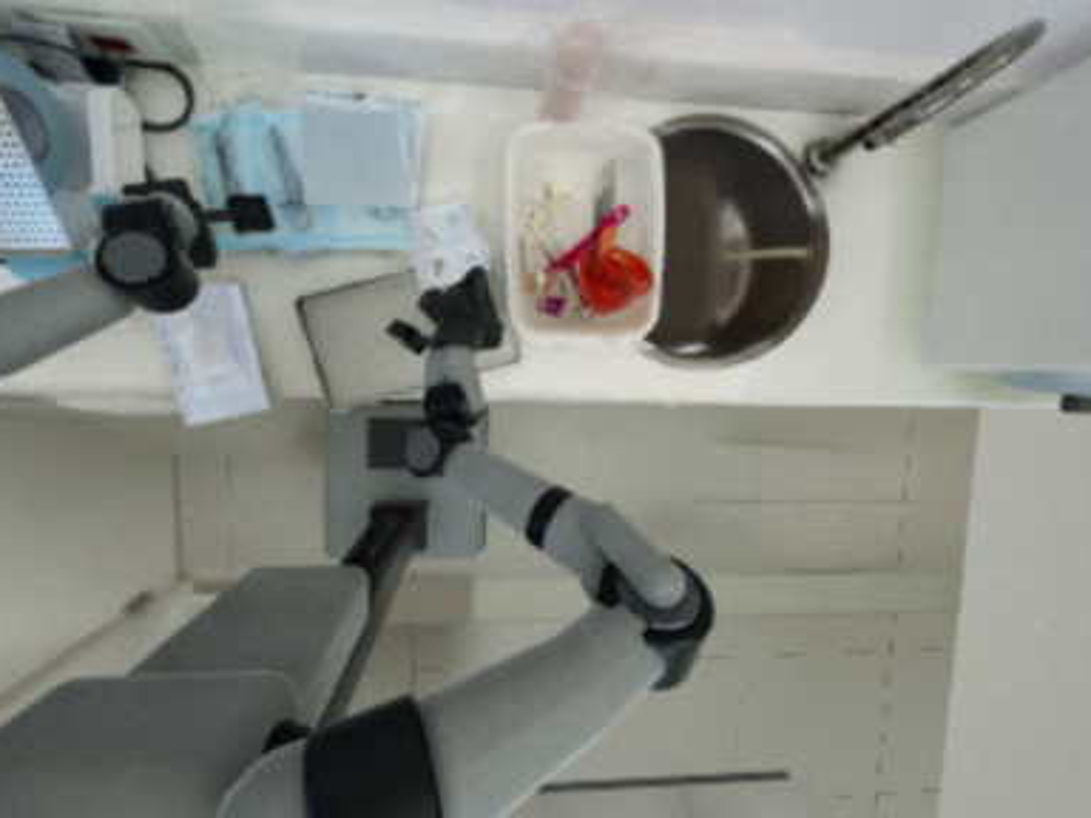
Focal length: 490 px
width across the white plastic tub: 0.23 meters
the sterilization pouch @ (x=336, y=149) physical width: 0.16 meters
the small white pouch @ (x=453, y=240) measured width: 0.10 meters
